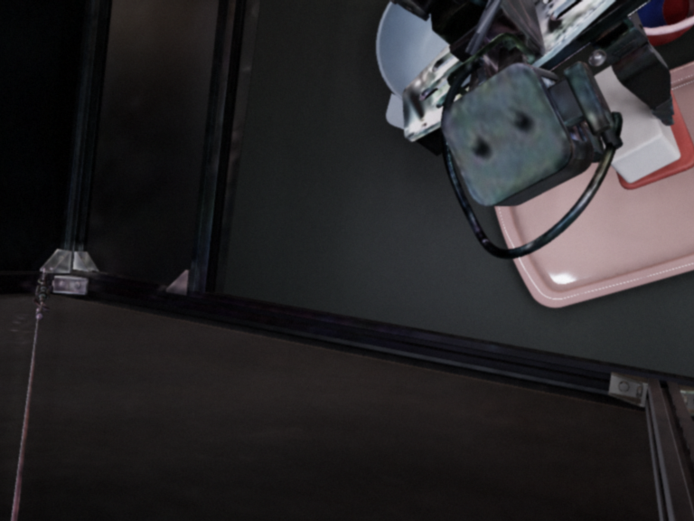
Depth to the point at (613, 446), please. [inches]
16.3 inches

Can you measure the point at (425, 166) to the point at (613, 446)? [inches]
11.7 inches

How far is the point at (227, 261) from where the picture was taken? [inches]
27.5 inches

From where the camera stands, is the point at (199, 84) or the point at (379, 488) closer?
the point at (379, 488)

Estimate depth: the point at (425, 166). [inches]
24.5 inches

